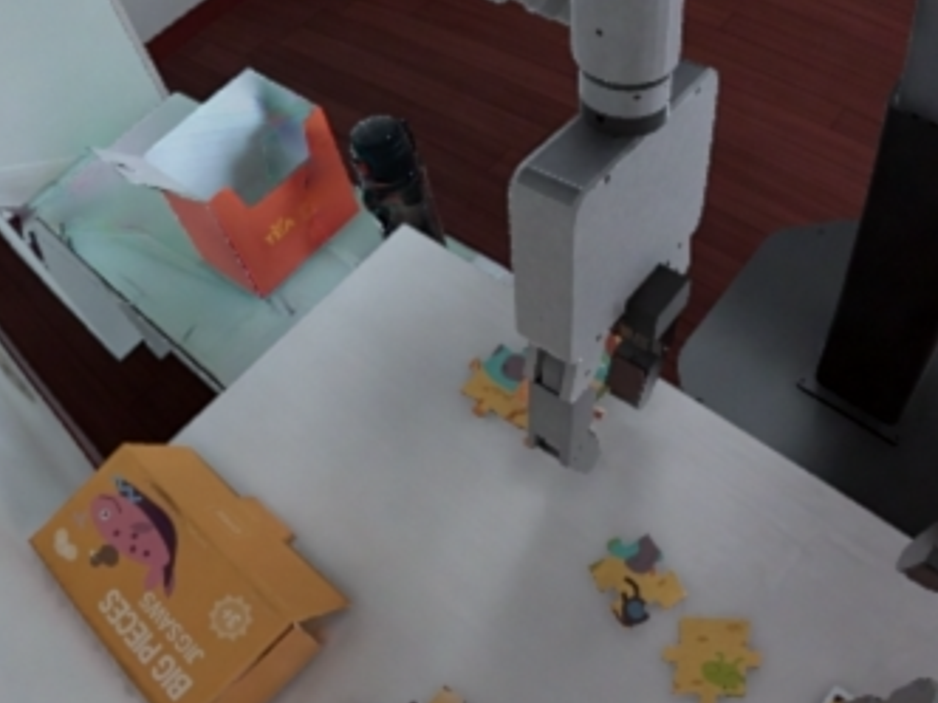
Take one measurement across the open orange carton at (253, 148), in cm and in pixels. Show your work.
Physical size ≈ 24.0 cm
Opposite edges: (180, 224), (302, 99)
Size in pixels = √((302 − 180)² + (224 − 99)²) = 175 px
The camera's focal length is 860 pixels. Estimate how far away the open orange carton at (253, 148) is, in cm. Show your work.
Depth = focal length × physical size / size in pixels = 860 × 24.0 / 175 = 117.9 cm
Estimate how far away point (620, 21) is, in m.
0.363
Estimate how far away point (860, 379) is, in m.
1.017
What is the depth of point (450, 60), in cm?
213.5
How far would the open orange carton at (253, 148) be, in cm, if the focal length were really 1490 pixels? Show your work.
Depth = focal length × physical size / size in pixels = 1490 × 24.0 / 175 = 204.3 cm
